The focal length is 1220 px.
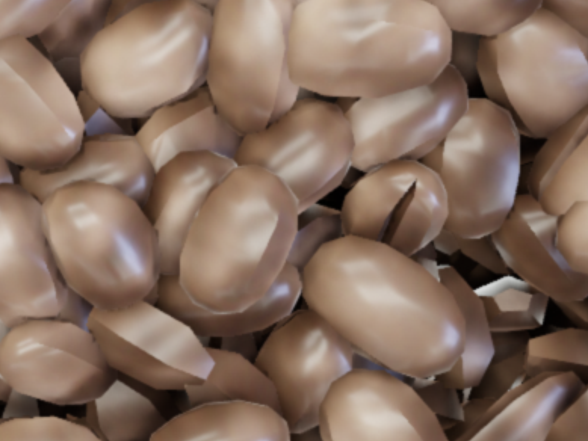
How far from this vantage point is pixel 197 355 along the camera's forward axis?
3.34 inches

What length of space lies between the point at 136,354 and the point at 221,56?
2.1 centimetres

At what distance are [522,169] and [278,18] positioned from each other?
0.026m

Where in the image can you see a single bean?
(253, 437)

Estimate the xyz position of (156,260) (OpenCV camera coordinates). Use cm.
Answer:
(-1.0, 0.3, 8.4)

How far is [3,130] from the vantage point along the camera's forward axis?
81 mm

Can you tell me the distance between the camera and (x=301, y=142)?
8.5cm

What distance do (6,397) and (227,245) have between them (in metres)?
0.024

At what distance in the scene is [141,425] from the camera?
90 millimetres

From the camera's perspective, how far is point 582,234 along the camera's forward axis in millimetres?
88

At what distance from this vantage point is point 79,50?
8.9 cm

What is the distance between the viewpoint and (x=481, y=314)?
3.98 inches

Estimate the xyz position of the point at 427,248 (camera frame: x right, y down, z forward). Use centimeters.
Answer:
(1.1, 0.2, 10.2)

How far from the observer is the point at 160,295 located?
0.088m
